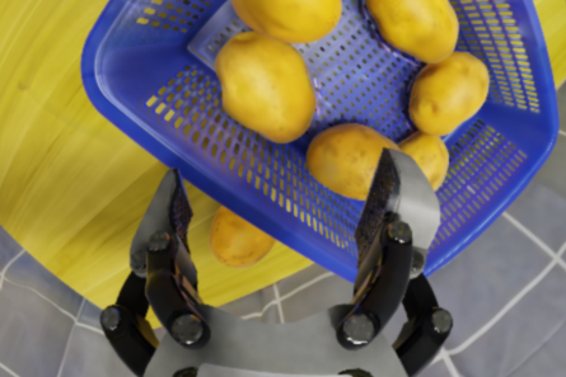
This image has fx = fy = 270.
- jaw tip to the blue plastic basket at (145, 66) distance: 11.1 cm.
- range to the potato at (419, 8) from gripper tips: 15.3 cm.
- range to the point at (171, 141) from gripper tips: 6.0 cm.
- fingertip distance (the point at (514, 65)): 23.2 cm.
